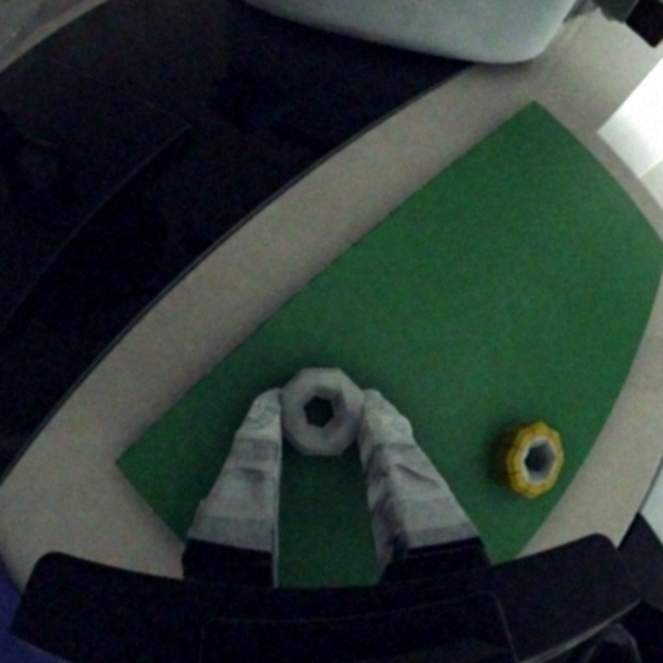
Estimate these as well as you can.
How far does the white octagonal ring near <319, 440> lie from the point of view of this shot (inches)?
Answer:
Looks like 4.2 inches.
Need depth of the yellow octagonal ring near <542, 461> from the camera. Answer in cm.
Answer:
11.8 centimeters or so.
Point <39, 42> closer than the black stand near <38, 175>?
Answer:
No.
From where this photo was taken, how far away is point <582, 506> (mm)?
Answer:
I'd say 136 millimeters.
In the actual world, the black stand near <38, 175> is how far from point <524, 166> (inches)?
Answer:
Around 10.4 inches, point to point.
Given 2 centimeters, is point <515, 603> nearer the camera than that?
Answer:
No.
